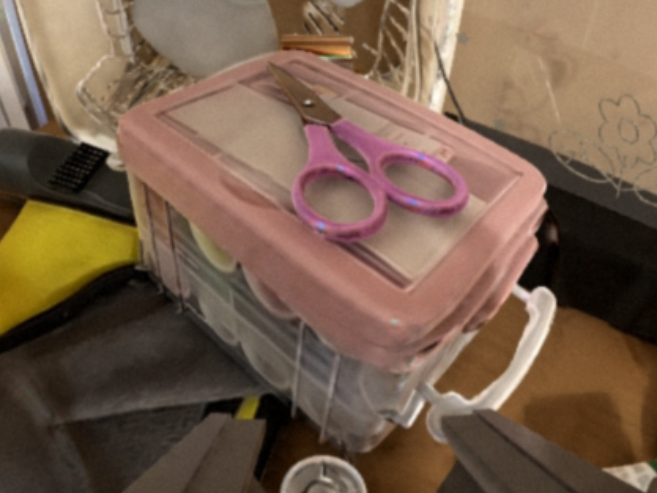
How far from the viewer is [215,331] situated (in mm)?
189

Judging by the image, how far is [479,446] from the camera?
0.269 ft

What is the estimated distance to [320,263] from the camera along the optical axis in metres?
0.12

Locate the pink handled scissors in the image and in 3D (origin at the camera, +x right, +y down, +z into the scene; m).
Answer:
(323, 144), at (-0.001, -0.030, 0.143)

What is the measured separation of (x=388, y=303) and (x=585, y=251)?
11.8cm

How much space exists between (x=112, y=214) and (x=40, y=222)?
0.04 meters

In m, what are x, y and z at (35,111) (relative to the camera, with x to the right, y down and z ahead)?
(-0.211, -0.098, 0.309)

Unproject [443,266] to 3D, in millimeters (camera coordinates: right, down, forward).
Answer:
(28, 5, 119)

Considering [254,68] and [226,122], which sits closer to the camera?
[226,122]

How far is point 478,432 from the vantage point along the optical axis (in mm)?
90

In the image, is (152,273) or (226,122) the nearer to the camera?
(226,122)

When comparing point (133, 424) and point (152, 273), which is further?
point (152, 273)

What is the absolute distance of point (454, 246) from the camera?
0.12 metres

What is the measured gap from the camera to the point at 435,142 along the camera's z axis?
162 mm

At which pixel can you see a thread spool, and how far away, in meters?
[319,481], 0.130 meters

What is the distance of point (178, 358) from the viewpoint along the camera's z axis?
0.18 metres

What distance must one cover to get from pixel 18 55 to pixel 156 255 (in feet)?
0.70

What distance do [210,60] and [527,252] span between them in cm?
19.2

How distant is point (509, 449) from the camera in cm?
7.9
